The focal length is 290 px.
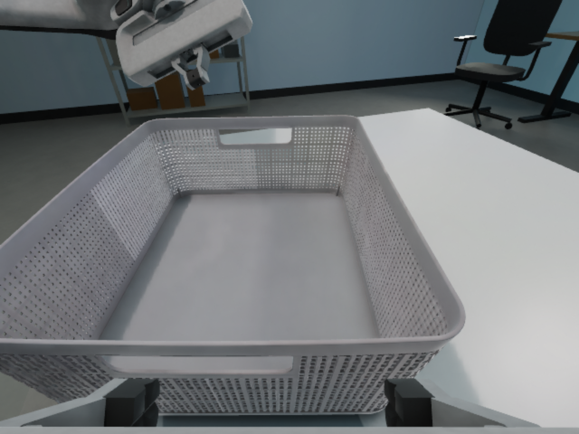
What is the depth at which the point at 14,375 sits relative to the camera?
0.601ft

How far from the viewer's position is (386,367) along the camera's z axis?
168mm

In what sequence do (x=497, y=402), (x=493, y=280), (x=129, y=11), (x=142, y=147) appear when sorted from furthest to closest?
(x=129, y=11) > (x=142, y=147) > (x=493, y=280) > (x=497, y=402)

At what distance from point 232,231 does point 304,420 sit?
0.795 feet

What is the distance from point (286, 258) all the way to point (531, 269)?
0.950 feet

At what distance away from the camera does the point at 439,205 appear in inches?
17.81

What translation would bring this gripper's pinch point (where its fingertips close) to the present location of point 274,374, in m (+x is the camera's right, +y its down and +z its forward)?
(-0.003, 0.028, 0.069)

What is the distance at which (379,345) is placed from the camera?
0.147 metres

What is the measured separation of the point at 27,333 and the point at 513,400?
0.376 metres

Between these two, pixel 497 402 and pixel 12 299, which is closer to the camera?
pixel 12 299

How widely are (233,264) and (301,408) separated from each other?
0.177 metres

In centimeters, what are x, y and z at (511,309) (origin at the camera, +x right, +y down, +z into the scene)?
(22.9, 9.6, 30.3)

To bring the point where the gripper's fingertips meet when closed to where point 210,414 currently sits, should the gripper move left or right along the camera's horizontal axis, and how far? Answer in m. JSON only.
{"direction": "left", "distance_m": 0.054}

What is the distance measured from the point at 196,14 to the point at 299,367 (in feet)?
1.487

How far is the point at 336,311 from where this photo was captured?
11.79 inches

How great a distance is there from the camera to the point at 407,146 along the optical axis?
62.6cm

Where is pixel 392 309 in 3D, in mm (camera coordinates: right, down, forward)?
(86, 78, 247)

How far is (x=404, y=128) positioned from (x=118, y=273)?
0.666 metres

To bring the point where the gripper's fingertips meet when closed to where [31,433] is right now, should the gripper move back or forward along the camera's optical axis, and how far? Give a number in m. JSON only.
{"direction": "back", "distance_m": 0.050}

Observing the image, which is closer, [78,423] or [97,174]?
[78,423]

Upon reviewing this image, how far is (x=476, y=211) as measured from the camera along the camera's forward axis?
0.440 meters

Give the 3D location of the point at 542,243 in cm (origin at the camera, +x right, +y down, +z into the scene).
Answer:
(32.8, 3.5, 38.1)

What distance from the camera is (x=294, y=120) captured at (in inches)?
16.49

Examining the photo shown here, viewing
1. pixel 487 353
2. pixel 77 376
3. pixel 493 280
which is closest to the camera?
pixel 77 376

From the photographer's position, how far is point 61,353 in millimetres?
155

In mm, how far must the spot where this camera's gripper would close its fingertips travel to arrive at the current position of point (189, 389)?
115

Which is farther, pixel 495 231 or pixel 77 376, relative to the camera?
pixel 495 231
